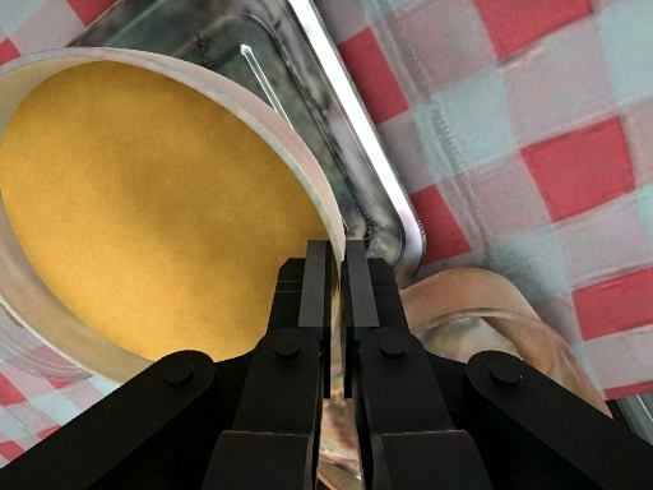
further back: the bowl at column 217, row 86 or the point at column 114, row 442 = the bowl at column 217, row 86
nearer the camera, the point at column 191, row 194 or the point at column 407, row 482 = the point at column 407, row 482
closest between the point at column 352, row 92 and the point at column 38, row 266 = the point at column 38, row 266
depth of the point at column 542, row 369 = 23.9 cm
distance from the bowl at column 217, row 86 to the point at column 191, row 194 = 3.5 cm
